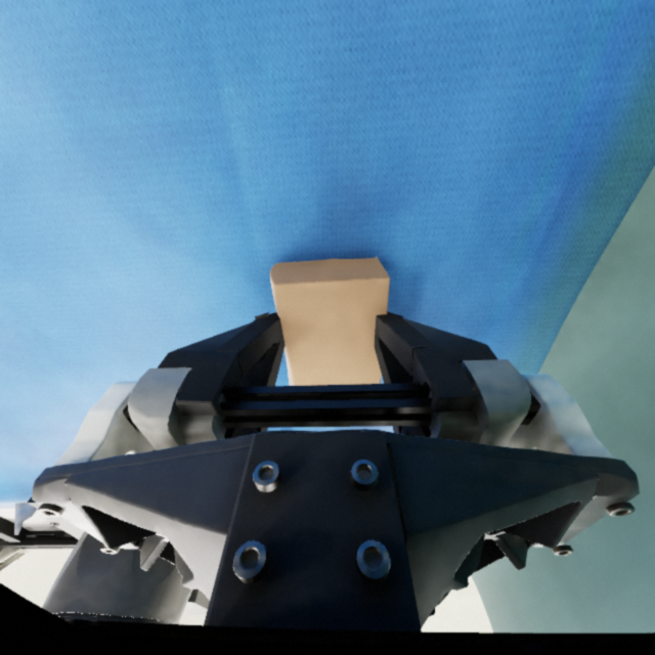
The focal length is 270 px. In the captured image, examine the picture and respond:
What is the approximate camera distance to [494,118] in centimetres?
11.3

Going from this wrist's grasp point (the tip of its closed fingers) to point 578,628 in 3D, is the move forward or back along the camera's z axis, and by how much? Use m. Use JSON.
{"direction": "forward", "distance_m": 0.038}

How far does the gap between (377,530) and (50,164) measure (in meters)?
0.196

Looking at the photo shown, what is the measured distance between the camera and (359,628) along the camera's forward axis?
33mm

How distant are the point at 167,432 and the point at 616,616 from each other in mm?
298

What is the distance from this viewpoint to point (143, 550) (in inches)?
3.22

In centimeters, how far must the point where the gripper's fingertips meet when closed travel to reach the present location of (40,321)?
19.7

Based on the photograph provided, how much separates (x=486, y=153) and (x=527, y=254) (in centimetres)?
6.2

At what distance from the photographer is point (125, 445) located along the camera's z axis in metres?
0.085

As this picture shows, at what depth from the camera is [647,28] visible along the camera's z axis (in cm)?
9.8

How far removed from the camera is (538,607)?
242 millimetres

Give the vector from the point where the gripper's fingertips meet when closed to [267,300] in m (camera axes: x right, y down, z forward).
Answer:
(-0.039, -0.008, 0.005)

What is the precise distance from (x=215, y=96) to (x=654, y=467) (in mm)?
288

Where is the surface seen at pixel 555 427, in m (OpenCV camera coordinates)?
(0.064, 0.028, 0.074)

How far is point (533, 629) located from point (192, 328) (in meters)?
0.412

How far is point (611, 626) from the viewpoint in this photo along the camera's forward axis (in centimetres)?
17.6

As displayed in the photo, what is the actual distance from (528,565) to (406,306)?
0.286 meters

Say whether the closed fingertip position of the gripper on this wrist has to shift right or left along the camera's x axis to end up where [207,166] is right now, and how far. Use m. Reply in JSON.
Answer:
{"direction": "left", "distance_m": 0.057}

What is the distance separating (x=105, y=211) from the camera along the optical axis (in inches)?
5.42

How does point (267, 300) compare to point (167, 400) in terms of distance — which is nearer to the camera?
point (167, 400)

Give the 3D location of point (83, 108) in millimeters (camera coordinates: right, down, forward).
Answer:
(-104, -93, 113)

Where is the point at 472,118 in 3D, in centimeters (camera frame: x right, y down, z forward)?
(6.2, -9.0, 11.4)

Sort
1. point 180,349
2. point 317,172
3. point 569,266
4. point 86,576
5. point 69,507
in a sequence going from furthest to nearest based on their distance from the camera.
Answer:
point 86,576
point 569,266
point 317,172
point 180,349
point 69,507

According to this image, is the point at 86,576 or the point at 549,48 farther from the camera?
the point at 86,576

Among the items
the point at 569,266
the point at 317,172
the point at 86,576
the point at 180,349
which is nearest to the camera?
the point at 180,349

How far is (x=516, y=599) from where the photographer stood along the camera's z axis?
0.273 m

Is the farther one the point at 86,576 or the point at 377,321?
the point at 86,576
